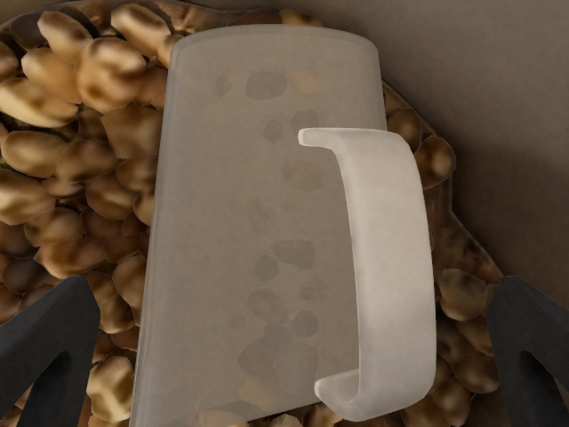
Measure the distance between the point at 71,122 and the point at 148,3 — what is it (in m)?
0.043

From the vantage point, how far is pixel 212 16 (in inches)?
5.21

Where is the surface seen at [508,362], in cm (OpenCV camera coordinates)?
(4.6, 3.1, 9.1)

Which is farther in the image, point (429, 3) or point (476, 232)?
point (476, 232)

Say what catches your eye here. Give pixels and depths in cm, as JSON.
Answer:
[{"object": "plastic scoop", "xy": [262, 267], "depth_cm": 8.2}]

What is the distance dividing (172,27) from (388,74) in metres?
0.065

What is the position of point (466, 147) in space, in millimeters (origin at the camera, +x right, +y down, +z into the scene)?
(54, -20, 130)

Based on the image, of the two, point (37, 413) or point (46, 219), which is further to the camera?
point (46, 219)

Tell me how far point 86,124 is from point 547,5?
12.0 cm

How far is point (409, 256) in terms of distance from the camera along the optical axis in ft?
0.228

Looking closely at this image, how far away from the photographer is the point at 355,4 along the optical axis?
10.9 centimetres

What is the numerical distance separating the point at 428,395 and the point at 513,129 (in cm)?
9.7

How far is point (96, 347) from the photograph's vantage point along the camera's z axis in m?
0.160

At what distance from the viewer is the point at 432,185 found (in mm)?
133

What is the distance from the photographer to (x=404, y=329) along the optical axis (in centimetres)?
6.9

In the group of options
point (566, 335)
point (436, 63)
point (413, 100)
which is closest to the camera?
point (566, 335)

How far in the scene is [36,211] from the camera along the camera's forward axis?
13.8 cm

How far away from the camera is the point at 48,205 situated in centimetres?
14.0
